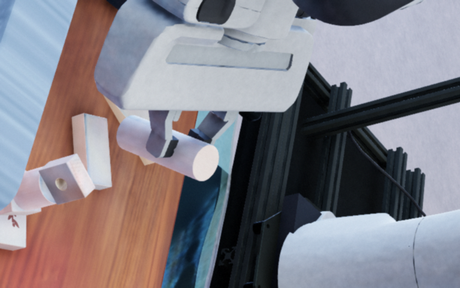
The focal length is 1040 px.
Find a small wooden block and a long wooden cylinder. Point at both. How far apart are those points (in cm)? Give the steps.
Small wooden block: at (61, 173), depth ≈ 74.3 cm
Long wooden cylinder: at (193, 164), depth ≈ 79.8 cm
Offset across the image ≈ 9.2 cm
Depth offset = 79.8 - 74.3 = 5.5 cm
Straight-line distance = √(offset across the image² + depth offset²) = √(9.2² + 5.5²) = 10.7 cm
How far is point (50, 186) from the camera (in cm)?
75.4
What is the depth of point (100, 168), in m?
0.876
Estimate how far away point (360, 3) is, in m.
0.628
